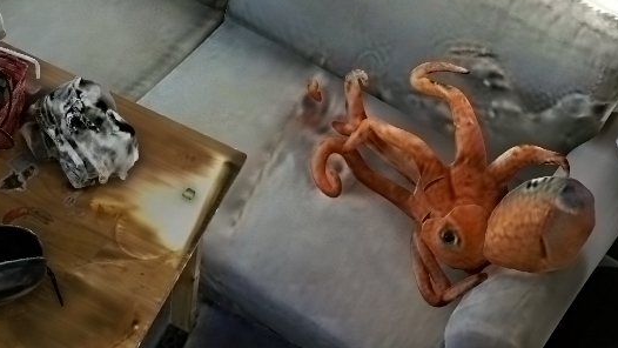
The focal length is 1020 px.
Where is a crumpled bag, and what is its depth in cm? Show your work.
Location: (94, 140)
Edge pixels: (50, 92), (108, 177)
Apparent size = √((108 - 50)² + (177 - 92)²) = 103 px
Physical size ≈ 15.7 cm
Distance from the camera = focal length × physical size / apparent size = 1020 × 15.7 / 103 = 155.5 cm
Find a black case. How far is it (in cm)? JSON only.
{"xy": [8, 253], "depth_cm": 140.8}
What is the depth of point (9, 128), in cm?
152.6
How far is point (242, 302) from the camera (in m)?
2.082
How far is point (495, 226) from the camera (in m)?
1.834
